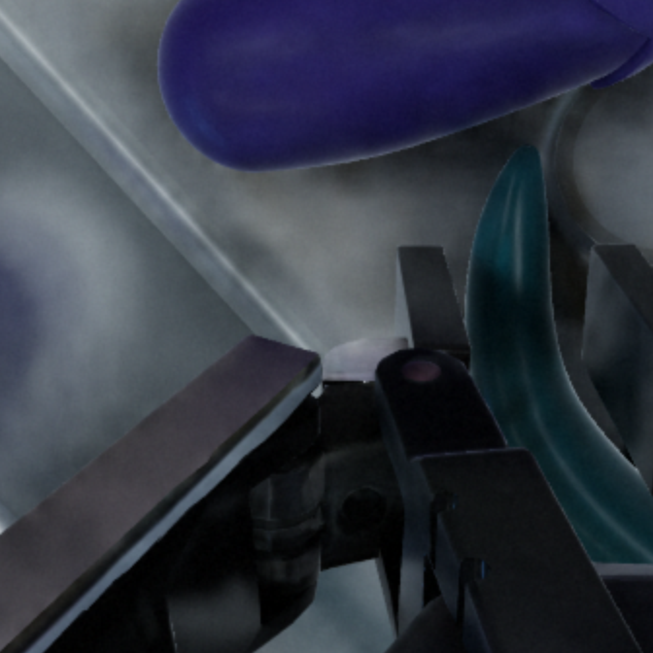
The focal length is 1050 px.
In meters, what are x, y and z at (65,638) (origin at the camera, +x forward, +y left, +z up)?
(0.090, 0.021, -0.025)

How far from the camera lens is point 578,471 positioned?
0.17m

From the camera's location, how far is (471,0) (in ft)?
0.43

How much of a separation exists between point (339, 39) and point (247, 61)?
1.3 cm

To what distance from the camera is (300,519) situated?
4.78 inches

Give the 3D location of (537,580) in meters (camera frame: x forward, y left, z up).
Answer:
(0.086, -0.017, -0.020)

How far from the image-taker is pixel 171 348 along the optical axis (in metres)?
0.17

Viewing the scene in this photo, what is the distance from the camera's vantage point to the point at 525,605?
0.08m

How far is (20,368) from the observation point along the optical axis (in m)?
0.14

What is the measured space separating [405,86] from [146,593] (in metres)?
0.07

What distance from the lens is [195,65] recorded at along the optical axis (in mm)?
142

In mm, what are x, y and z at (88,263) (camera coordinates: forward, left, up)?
(162, 37, 10)

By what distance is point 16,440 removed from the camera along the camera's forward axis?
0.14 meters

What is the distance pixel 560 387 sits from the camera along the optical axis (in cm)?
17.3
